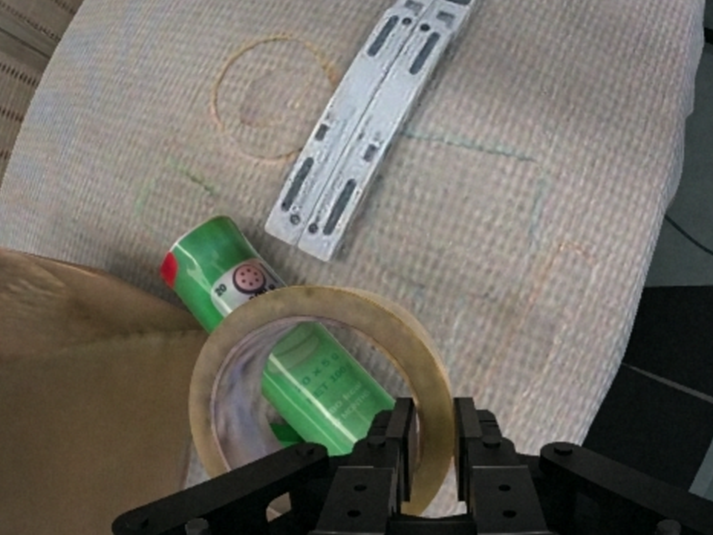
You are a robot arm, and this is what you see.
Prompt: where's the white folded laptop stand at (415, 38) from the tool tip, lateral vertical and depth
Give it in metres. No need to be exact.
Response: left by 0.02, then up by 0.24, then forward by 0.20

